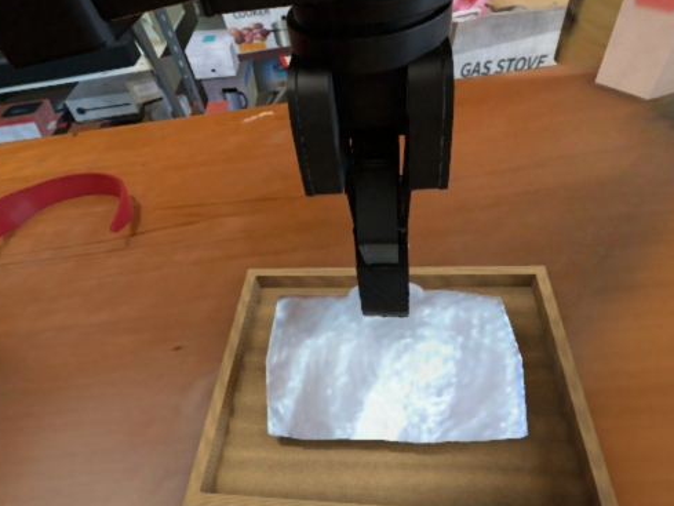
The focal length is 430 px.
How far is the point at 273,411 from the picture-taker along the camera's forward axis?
0.270 metres

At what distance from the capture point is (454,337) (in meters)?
0.255

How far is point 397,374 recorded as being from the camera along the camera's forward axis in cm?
25.1

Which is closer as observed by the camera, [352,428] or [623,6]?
[352,428]

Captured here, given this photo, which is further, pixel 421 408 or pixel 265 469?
pixel 265 469

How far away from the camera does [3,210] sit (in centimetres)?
46.7

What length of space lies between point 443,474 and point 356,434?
0.191 ft

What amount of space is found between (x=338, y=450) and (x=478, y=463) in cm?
8.7

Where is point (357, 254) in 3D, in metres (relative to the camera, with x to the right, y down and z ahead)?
(0.010, 0.001, 0.204)

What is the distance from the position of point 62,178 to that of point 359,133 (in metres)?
0.455

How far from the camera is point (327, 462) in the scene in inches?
10.84

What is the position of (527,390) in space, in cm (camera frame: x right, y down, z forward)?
(12.8, 9.3, 29.1)

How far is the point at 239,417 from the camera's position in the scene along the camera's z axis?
0.302 meters

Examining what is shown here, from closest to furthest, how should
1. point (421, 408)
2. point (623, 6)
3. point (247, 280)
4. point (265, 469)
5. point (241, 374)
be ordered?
point (421, 408) < point (265, 469) < point (241, 374) < point (247, 280) < point (623, 6)

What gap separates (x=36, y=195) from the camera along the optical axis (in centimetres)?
49.0

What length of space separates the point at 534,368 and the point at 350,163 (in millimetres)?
205

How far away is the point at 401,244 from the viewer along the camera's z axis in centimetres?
20.0

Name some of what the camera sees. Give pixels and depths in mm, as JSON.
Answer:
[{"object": "white rectangular sheet", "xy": [458, 349], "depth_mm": 251}, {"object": "loose red carrying handle", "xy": [8, 219], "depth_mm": 473}, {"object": "wooden tray", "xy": [586, 457], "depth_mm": 248}]
